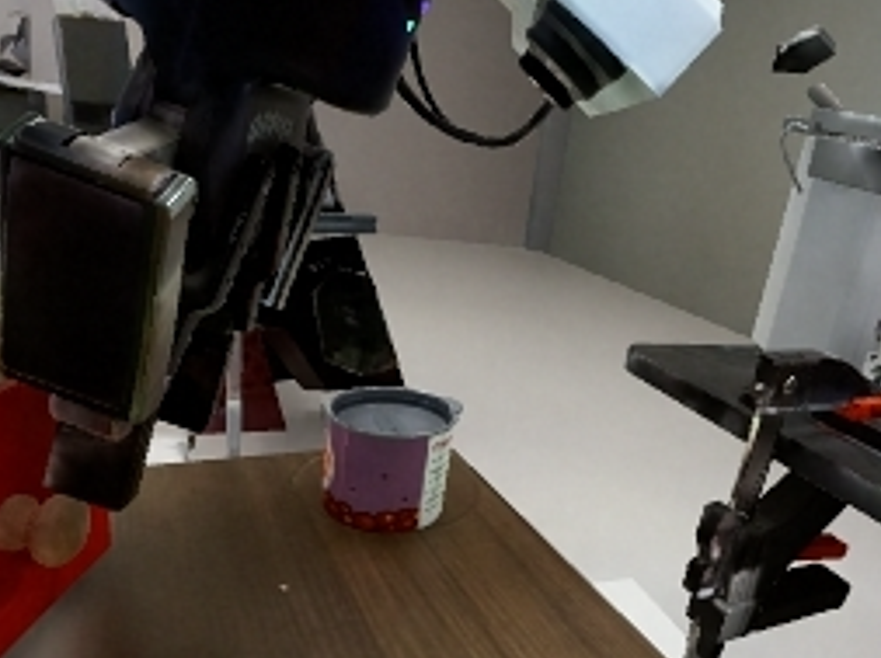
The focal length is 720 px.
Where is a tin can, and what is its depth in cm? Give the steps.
Pixel: (370, 471)
Endpoints: (324, 457), (448, 462)
Span in pixels = √((448 − 324)² + (462 − 457)²) = 124 px
Real span ≈ 6.0 cm
Distance from the camera = focal length × real span ÷ span in pixels = 720 × 6.0 ÷ 124 = 34.8 cm
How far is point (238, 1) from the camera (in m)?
0.154
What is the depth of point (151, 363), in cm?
15.8
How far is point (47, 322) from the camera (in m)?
0.150
